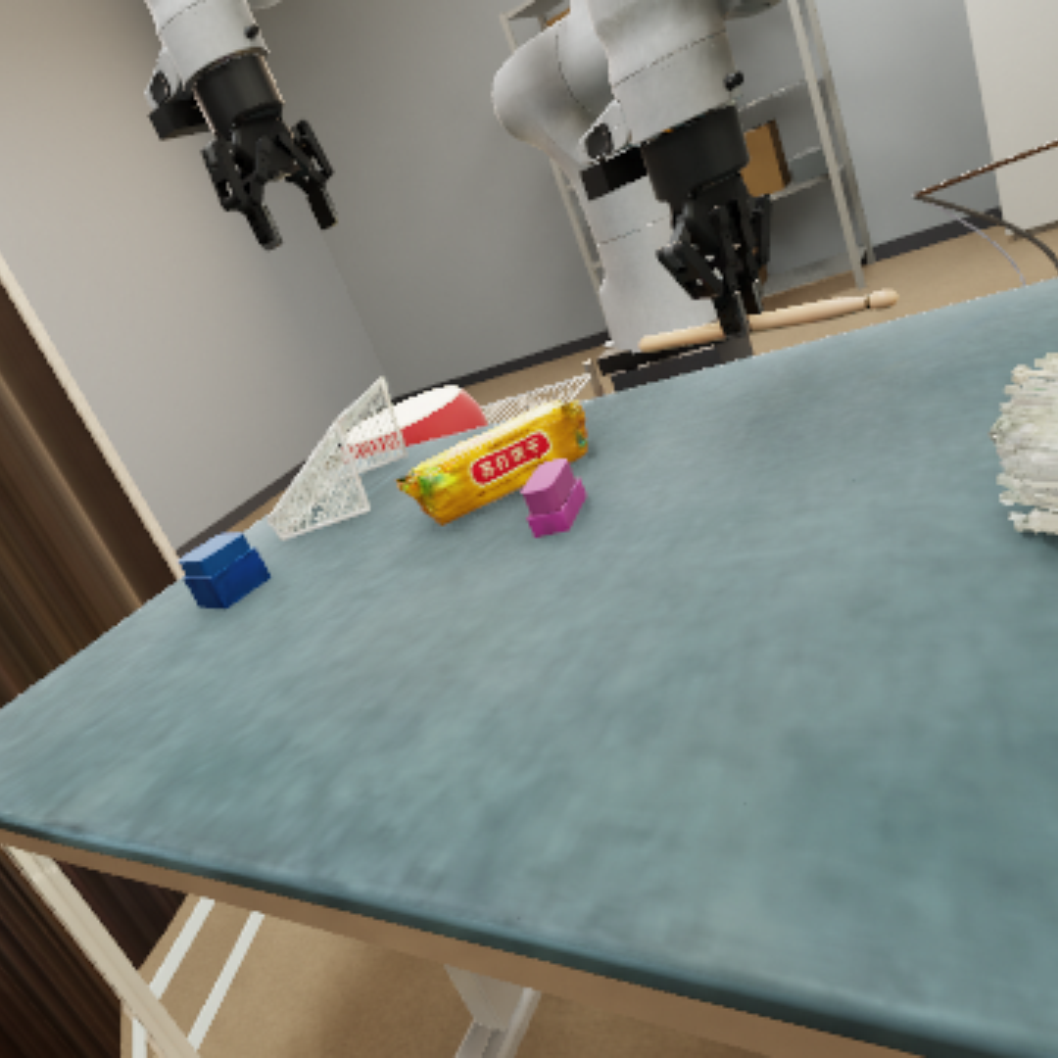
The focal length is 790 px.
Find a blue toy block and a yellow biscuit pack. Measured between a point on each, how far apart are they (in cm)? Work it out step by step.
Blue toy block: at (221, 583), depth ≈ 80.7 cm
Yellow biscuit pack: at (477, 480), depth ≈ 74.9 cm
Offset in the image plane ≈ 27.6 cm
Depth offset = 80.7 − 74.9 = 5.8 cm
Straight-line distance = √(offset in the image plane² + depth offset²) = √(27.6² + 5.8²) = 28.2 cm
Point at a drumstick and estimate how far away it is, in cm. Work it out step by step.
Position in the image: (803, 318)
Opposite edges: (750, 326), (899, 296)
Size in the image = √((899 − 750)² + (326 − 296)²) = 152 px
Real size ≈ 11.4 cm
Distance from the camera = focal length × real size ÷ size in the image = 790 × 11.4 ÷ 152 = 59.2 cm
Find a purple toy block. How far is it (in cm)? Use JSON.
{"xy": [553, 504], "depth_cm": 62.2}
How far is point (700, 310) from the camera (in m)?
0.965
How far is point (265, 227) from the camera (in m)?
0.758
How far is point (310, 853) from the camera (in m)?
0.399
